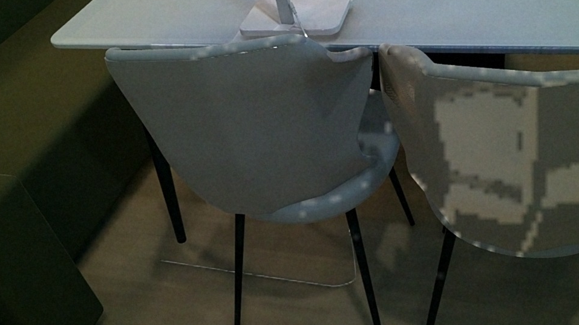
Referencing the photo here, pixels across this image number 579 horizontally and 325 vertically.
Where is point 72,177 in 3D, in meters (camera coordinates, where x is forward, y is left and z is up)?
(1.819, 0.646, -0.044)

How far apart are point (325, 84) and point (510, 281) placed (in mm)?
866

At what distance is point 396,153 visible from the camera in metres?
1.369

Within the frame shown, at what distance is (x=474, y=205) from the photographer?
987 mm

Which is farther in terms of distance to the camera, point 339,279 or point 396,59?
point 339,279

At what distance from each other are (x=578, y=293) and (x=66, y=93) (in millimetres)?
1588

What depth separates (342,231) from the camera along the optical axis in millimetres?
1800

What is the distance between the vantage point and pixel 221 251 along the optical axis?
1834 mm

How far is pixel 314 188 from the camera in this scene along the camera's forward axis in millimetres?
1221

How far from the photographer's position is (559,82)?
73.4cm

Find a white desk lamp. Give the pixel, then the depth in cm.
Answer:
(285, 7), 118.6 cm

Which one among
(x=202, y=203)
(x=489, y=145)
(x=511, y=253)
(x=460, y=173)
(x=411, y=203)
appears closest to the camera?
(x=489, y=145)

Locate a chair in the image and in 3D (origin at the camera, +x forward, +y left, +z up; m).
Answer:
(295,116), at (1.034, -0.011, 0.080)

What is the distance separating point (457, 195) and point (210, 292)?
0.948 metres

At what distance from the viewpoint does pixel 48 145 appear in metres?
1.725

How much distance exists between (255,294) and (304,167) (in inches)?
25.78

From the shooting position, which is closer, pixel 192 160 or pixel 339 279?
pixel 192 160

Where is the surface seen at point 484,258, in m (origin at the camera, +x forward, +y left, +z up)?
(1.623, -0.536, -0.264)

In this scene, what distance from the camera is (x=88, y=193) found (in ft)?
6.188
